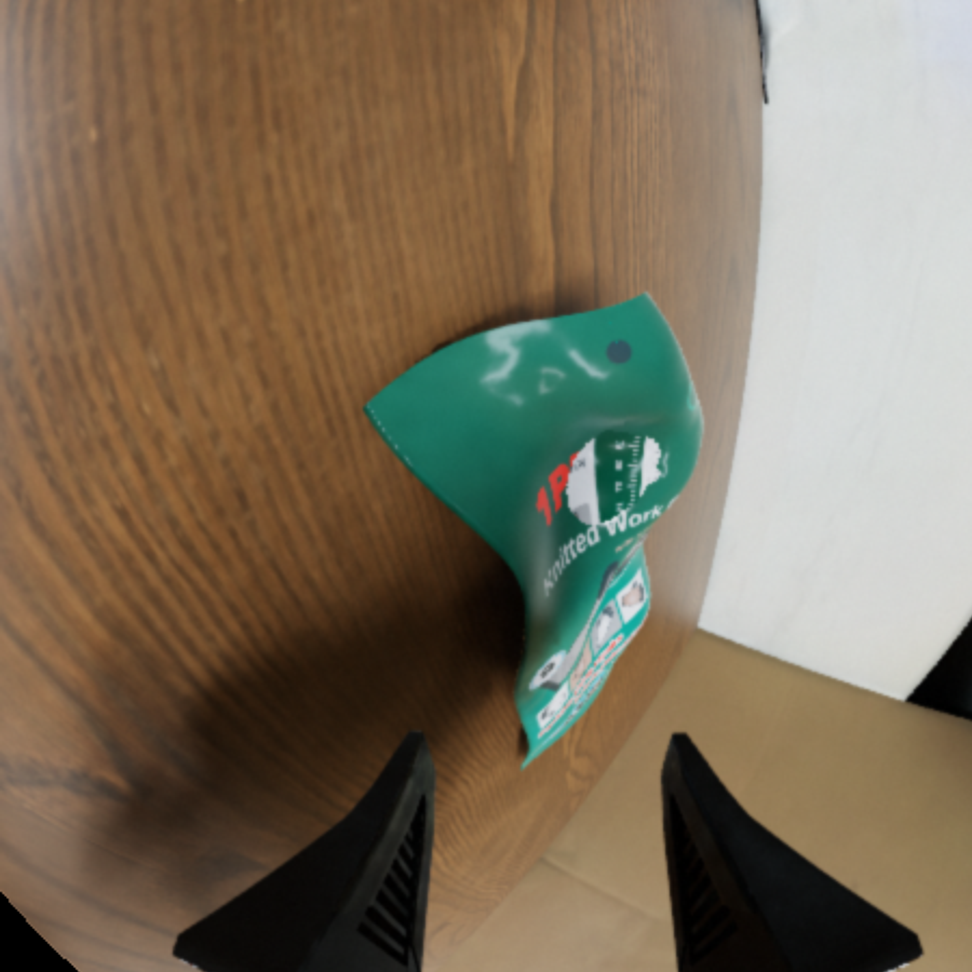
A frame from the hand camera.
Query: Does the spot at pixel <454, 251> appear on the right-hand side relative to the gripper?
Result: no
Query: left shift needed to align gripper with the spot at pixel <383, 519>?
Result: yes
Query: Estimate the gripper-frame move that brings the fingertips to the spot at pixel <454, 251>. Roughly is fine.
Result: left 0.03 metres; up 0.12 metres; forward 0.06 metres
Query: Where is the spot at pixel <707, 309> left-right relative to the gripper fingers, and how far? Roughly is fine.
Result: right 0.11 metres
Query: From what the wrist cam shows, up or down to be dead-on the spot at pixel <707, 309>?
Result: up
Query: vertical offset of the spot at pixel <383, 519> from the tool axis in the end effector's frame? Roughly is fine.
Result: up 0.04 metres
